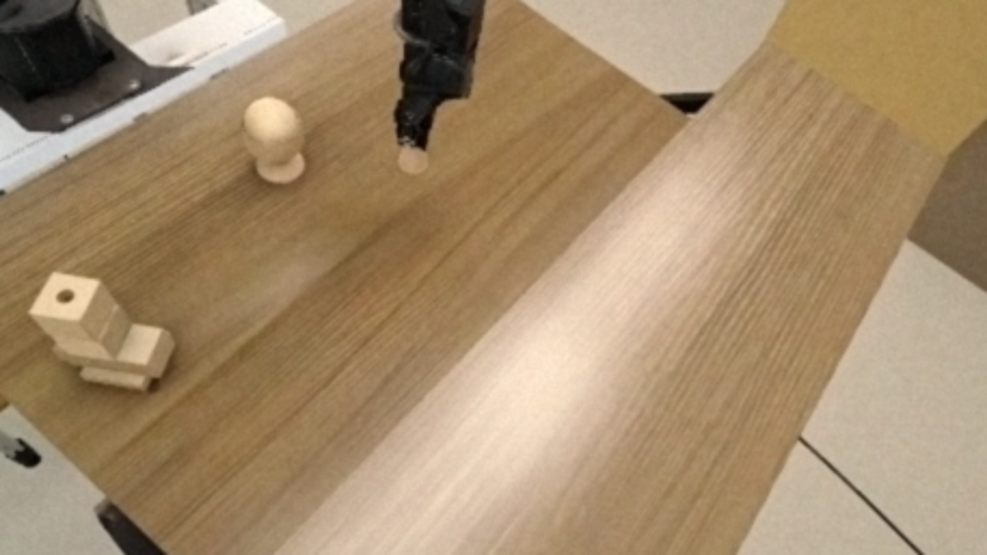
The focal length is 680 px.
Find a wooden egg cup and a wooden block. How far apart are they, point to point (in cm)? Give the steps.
Wooden egg cup: at (275, 160), depth ~ 57.9 cm
Wooden block: at (65, 296), depth ~ 42.9 cm
Difference across the image ~ 13.0 cm
Depth difference = 57.9 - 42.9 = 15.0 cm
Total distance = sqrt(difference across the image**2 + depth difference**2) = sqrt(13.0**2 + 15.0**2) = 19.8 cm
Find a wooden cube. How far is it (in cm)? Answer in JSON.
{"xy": [104, 350], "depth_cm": 45.1}
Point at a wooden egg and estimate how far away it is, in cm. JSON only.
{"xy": [277, 124], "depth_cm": 55.6}
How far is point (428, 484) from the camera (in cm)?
37.8
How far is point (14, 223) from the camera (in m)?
0.540
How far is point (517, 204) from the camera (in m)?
0.657
